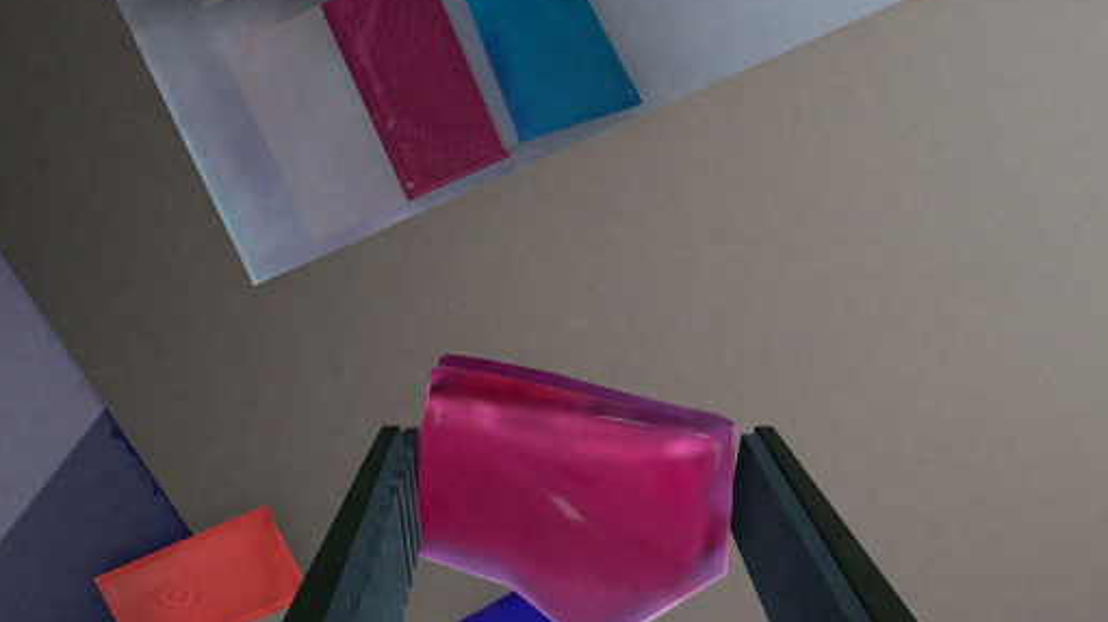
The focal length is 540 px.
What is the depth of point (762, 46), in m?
0.161
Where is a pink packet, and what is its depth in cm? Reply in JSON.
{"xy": [560, 527], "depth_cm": 10.2}
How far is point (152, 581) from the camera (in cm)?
17.3
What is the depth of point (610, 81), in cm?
15.6
